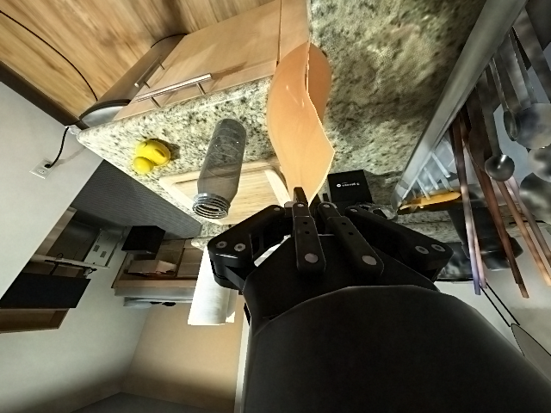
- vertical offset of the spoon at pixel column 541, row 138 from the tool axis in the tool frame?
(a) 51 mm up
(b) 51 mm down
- a
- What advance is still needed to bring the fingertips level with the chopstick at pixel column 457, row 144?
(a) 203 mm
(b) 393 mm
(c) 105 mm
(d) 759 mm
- c
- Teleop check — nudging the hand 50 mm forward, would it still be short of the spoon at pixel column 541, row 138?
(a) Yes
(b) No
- b
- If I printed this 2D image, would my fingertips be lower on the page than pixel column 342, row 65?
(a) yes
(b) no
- a
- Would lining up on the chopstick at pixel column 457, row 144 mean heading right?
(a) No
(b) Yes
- b
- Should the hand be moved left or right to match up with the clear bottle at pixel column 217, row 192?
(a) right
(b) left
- b
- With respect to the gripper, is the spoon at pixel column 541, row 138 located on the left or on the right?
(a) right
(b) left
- a
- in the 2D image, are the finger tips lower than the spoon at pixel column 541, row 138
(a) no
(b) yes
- b
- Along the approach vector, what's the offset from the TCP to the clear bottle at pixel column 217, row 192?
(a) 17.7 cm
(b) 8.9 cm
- b
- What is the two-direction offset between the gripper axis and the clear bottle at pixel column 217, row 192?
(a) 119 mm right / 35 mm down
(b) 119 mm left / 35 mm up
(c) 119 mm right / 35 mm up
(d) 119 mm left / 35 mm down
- d
